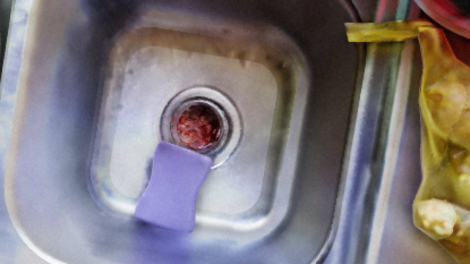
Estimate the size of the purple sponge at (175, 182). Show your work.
Real size ~ 10.1 cm
Edges: (161, 227), (187, 149)
Apparent size = sqrt((187 - 161)**2 + (227 - 149)**2) = 82 px
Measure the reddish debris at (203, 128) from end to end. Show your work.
Real size ~ 5.6 cm
Edges: (179, 121), (219, 133)
Apparent size = sqrt((219 - 179)**2 + (133 - 121)**2) = 42 px
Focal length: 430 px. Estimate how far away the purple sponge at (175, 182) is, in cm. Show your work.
Distance = focal length * real size / apparent size = 430 * 10.1 / 82 = 53.0 cm
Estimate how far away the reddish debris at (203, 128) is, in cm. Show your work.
Distance = focal length * real size / apparent size = 430 * 5.6 / 42 = 57.3 cm
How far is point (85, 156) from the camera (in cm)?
53.0
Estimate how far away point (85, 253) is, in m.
0.416
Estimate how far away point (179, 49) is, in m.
0.545
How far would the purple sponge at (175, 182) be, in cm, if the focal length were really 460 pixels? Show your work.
Distance = focal length * real size / apparent size = 460 * 10.1 / 82 = 56.7 cm
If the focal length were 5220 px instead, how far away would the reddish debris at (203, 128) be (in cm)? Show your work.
Distance = focal length * real size / apparent size = 5220 * 5.6 / 42 = 696.0 cm
